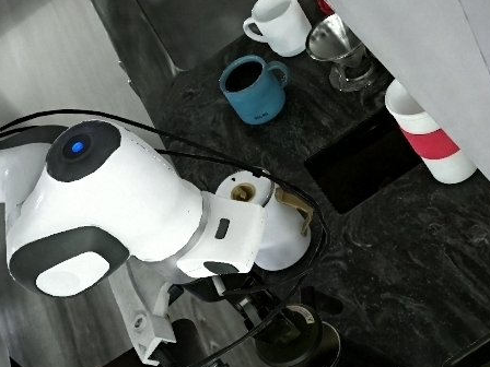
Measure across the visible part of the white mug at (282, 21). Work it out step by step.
Real size ~ 9.0 cm
Opposite edges: (269, 45), (296, 0)
Apparent size = sqrt((296 - 269)**2 + (45 - 0)**2) = 52 px
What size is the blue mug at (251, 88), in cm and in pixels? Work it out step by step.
Real size ~ 10.9 cm
Opposite edges: (220, 81), (285, 97)
Apparent size = sqrt((285 - 220)**2 + (97 - 81)**2) = 67 px
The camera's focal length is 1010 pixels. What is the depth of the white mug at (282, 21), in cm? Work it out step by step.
Distance = focal length * real size / apparent size = 1010 * 9.0 / 52 = 174.8 cm
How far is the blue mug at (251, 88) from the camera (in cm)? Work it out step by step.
Distance = focal length * real size / apparent size = 1010 * 10.9 / 67 = 164.3 cm
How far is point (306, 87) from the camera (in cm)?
164.6
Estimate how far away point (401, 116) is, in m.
1.279
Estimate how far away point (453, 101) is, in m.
0.707
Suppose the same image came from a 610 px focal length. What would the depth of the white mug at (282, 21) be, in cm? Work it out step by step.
Distance = focal length * real size / apparent size = 610 * 9.0 / 52 = 105.6 cm
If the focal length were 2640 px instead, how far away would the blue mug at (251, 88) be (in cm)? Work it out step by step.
Distance = focal length * real size / apparent size = 2640 * 10.9 / 67 = 429.5 cm
